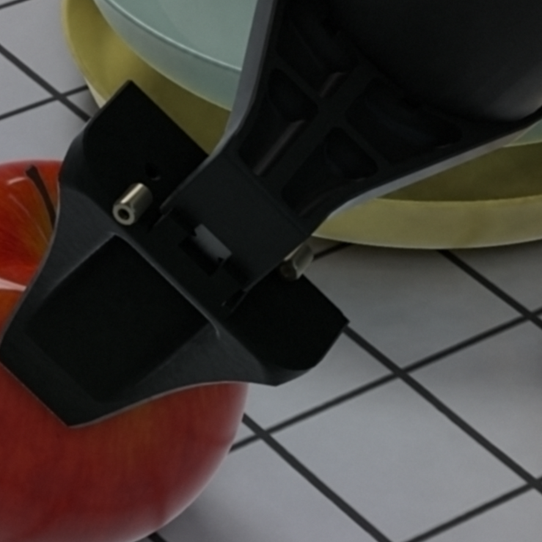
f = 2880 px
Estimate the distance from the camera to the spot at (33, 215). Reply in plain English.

The spot at (33, 215) has a depth from the camera of 0.587 meters.

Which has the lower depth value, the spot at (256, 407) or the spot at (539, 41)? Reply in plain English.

Between the spot at (539, 41) and the spot at (256, 407), the nearer to the camera turns out to be the spot at (539, 41).

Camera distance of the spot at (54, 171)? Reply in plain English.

The distance from the camera to the spot at (54, 171) is 0.596 meters.

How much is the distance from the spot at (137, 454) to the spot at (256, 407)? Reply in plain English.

As the crow flies, the spot at (137, 454) to the spot at (256, 407) is 0.089 meters.

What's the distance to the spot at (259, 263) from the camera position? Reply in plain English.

The spot at (259, 263) is at a depth of 0.469 meters.

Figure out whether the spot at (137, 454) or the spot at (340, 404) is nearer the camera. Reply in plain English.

Looking at the spot at (340, 404) and the spot at (137, 454), the camera sits closer to the spot at (137, 454).

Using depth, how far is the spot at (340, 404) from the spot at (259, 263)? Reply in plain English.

The Euclidean distance from the spot at (340, 404) to the spot at (259, 263) measures 0.191 meters.

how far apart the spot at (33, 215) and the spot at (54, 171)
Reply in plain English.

Straight-line distance, the spot at (33, 215) to the spot at (54, 171): 0.013 meters.

